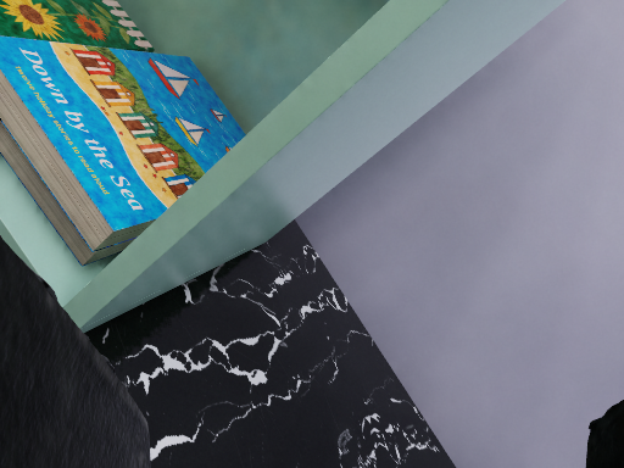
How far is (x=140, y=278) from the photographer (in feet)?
0.957

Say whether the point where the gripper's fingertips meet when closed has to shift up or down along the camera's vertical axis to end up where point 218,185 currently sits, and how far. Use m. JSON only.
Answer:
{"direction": "up", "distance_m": 0.047}

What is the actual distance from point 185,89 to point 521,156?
0.281 meters

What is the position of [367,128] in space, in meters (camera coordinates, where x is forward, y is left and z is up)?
(0.335, -0.031, 0.059)

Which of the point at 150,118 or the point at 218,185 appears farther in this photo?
the point at 150,118

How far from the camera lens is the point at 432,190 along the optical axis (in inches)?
21.23

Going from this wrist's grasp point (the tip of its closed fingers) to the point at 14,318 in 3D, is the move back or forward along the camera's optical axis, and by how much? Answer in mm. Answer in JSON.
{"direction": "back", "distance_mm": 40}

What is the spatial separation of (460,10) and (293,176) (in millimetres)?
122

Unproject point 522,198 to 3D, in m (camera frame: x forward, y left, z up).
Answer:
(0.505, -0.179, 0.031)

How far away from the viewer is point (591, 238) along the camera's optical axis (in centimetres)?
48.4

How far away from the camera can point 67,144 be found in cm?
31.6

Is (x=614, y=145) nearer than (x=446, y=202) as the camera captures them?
Yes

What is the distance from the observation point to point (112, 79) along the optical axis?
384mm

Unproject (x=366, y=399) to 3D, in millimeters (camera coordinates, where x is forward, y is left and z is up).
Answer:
(504, -46, -140)

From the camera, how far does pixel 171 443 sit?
1.080 feet

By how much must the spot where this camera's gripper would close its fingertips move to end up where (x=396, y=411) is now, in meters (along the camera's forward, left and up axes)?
(0.440, -0.067, -0.132)

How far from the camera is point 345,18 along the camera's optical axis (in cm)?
45.7

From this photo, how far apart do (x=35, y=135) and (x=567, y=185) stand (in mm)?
396

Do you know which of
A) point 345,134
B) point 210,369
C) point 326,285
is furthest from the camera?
point 326,285

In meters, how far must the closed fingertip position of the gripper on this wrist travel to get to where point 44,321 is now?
0.051

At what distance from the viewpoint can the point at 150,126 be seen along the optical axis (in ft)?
1.266

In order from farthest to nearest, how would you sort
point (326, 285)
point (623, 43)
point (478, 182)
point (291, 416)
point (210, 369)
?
point (326, 285) → point (478, 182) → point (623, 43) → point (291, 416) → point (210, 369)

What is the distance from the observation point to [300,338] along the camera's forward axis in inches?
19.02

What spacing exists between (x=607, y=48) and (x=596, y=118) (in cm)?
5.4

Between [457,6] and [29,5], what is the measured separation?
1.028 ft

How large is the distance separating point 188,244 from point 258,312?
0.178m
